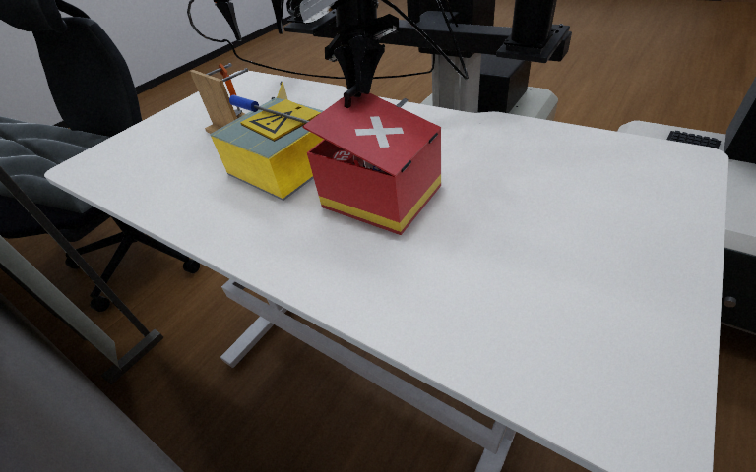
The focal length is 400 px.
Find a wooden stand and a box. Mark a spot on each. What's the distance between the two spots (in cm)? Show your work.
Wooden stand: at (220, 116), depth ~ 87.9 cm
Box: at (403, 138), depth ~ 57.6 cm
Offset across the image ~ 40.4 cm
Depth offset = 87.9 - 57.6 = 30.3 cm
Distance = sqrt(offset across the image**2 + depth offset**2) = sqrt(40.4**2 + 30.3**2) = 50.5 cm
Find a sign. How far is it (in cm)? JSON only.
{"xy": [269, 121], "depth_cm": 71.7}
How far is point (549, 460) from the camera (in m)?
1.010
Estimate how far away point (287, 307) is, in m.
0.541
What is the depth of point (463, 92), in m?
1.256
